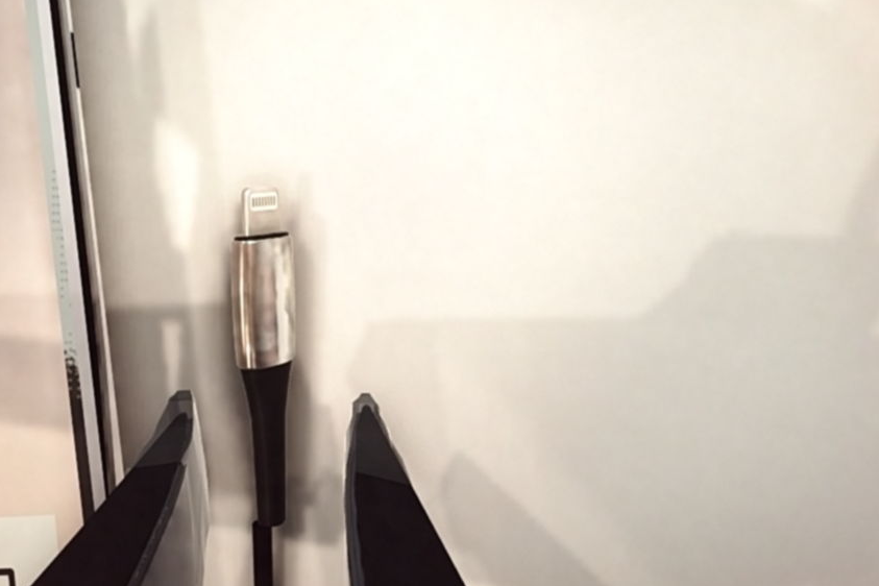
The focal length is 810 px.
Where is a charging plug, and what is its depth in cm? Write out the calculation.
Pixel: (267, 356)
Opposite edges: (260, 185), (268, 526)
Apparent size = sqrt((268 - 260)^2 + (526 - 185)^2) = 341 px
Physical size: about 5.1 cm
Distance = focal length * physical size / apparent size = 810 * 5.1 / 341 = 12.1 cm
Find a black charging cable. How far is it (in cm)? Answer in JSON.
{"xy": [261, 567], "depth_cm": 12.3}
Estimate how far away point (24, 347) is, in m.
0.113
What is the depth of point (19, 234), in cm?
11.4
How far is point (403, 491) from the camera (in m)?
0.088
